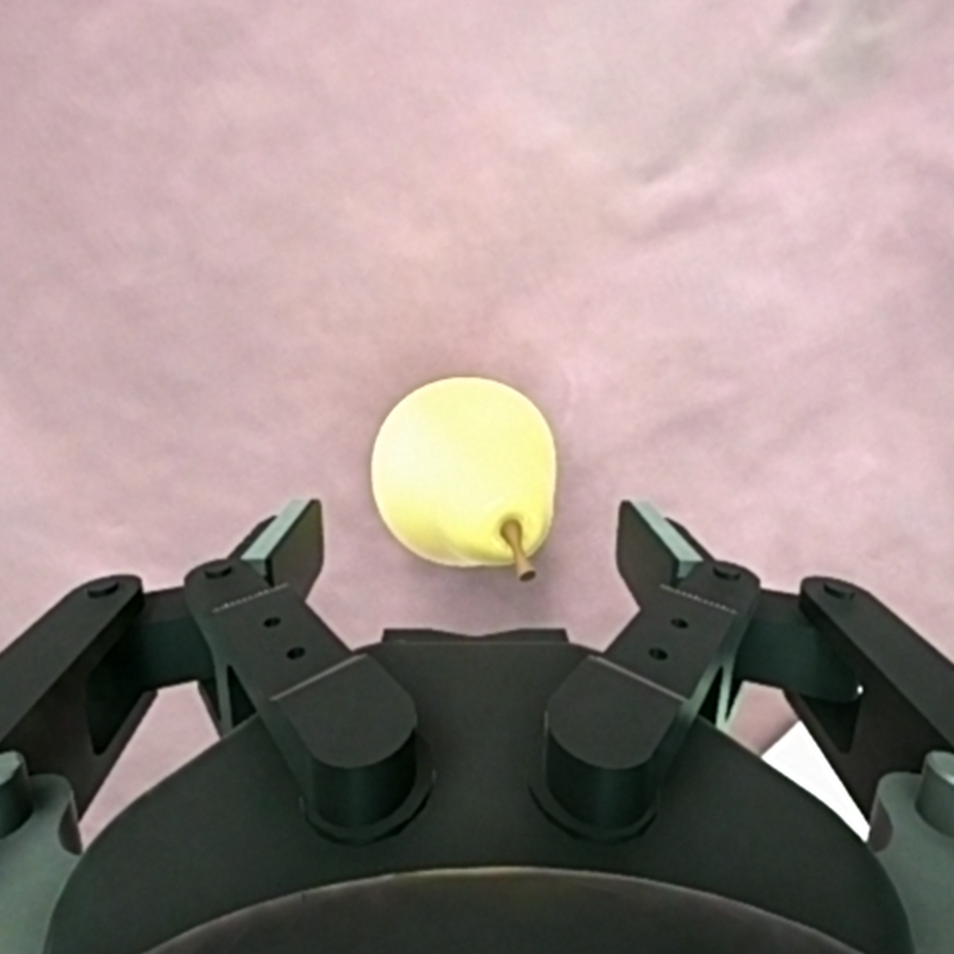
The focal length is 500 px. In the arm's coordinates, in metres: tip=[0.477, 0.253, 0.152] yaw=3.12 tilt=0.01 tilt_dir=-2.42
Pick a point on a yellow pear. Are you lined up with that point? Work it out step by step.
Yellow pear: at (478, 435)
Where the gripper would land: (467, 445)
Gap right in the image ≈ 0.003 m
Gap up in the image ≈ 0.023 m
Image right, in the arm's axes = (cos(yaw), sin(yaw)) = (cos(3.12), sin(3.12)) = (-1.000, 0.022)
Image up, in the arm's axes = (-sin(yaw), cos(yaw)) = (-0.022, -1.000)
Move = gap right · image right + gap up · image up = 0.003 · (-1.000, 0.022) + 0.023 · (-0.022, -1.000) = (-0.004, -0.023) m
Goal = tip + move = (0.477, 0.253) + (-0.004, -0.023) = (0.473, 0.230) m
Length of the move = √((-0.004)² + (-0.023)²) = 0.023 m
Lined up (within 0.02 m)? 0.023 ≥ 0.02, so no
